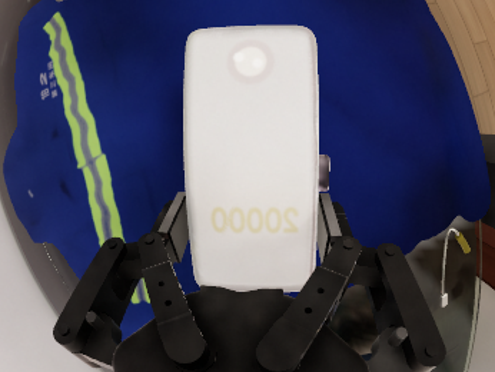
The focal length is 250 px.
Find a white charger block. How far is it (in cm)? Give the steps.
Location: (263, 87)
Opposite edges: (184, 158), (330, 158)
Apparent span = 330 − 184 = 146 px
True span ≈ 7.6 cm
Distance from the camera = focal length × true span ÷ apparent span = 250 × 7.6 ÷ 146 = 13.0 cm
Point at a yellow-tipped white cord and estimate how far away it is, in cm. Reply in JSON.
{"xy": [459, 236], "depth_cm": 30.1}
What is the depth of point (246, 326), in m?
0.069
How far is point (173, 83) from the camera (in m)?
0.283
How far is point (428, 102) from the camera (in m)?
0.285
